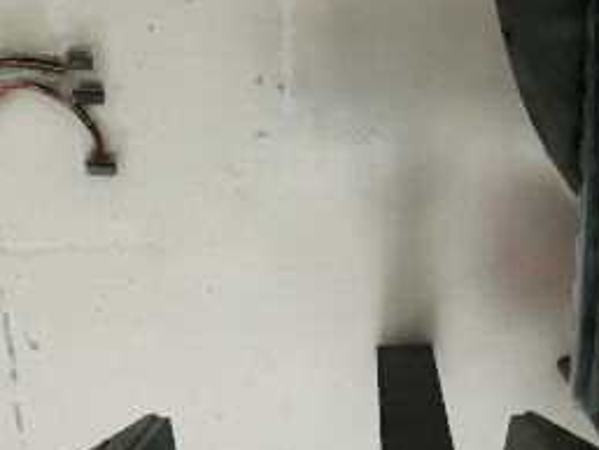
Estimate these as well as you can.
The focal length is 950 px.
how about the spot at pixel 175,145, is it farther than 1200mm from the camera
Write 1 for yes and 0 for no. 0
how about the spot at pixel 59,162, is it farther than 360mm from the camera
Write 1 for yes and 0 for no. 1
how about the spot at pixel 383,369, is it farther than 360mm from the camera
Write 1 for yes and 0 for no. 1
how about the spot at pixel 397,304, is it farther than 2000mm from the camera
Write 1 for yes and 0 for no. 0
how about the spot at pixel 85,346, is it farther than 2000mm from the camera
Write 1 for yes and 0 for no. 0
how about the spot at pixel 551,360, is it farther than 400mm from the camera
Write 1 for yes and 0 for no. 1
